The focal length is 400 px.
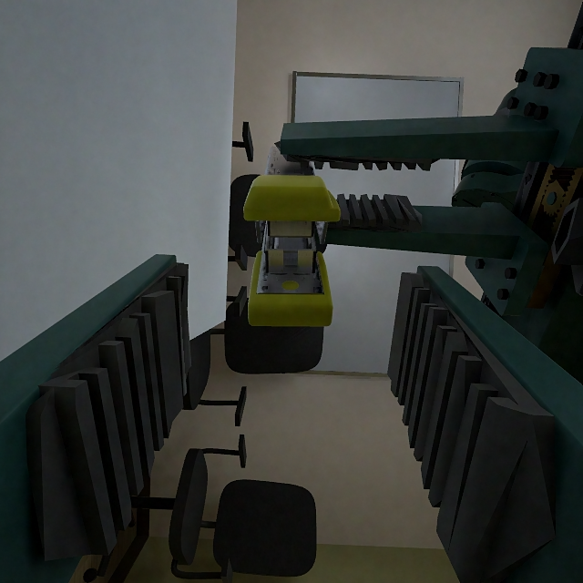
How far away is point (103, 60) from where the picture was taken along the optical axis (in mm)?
386

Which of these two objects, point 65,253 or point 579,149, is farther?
point 65,253

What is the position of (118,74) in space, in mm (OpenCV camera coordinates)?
(-182, -230, 420)

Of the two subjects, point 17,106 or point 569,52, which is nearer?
point 569,52

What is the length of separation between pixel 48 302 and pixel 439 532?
1.112 ft

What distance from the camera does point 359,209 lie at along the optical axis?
0.429 ft

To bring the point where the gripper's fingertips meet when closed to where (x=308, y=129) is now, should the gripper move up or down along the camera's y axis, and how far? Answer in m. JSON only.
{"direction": "up", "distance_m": 0.055}

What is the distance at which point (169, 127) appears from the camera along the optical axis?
0.591 m

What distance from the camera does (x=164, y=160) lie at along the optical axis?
0.573m

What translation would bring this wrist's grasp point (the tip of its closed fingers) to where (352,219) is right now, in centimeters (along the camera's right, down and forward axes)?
(1.9, -2.9, 4.8)

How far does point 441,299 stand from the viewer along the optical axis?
0.063 m

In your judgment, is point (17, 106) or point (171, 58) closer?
point (17, 106)

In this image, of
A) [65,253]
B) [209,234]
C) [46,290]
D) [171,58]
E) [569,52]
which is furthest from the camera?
[209,234]

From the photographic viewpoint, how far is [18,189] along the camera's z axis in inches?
10.86

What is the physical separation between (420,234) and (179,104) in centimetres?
62.3

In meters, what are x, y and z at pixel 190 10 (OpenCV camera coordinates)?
(-0.171, -0.478, 0.676)

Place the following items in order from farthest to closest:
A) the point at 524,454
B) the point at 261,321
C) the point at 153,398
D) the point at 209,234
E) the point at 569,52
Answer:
the point at 209,234 > the point at 569,52 > the point at 261,321 > the point at 153,398 > the point at 524,454

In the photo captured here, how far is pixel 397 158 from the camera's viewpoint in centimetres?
11.3

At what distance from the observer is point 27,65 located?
11.02 inches

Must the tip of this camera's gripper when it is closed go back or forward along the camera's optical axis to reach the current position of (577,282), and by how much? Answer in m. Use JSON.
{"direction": "forward", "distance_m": 0.018}

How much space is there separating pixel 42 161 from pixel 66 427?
33.0 cm

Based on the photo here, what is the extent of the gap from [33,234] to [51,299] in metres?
0.054

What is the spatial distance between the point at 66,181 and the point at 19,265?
0.090 meters

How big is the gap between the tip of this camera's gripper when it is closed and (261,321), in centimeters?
0.8

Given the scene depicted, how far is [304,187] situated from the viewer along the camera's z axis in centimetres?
7.1

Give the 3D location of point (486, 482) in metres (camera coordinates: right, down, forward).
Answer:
(0.019, 0.019, 0.039)

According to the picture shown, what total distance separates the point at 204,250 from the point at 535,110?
2.553 feet
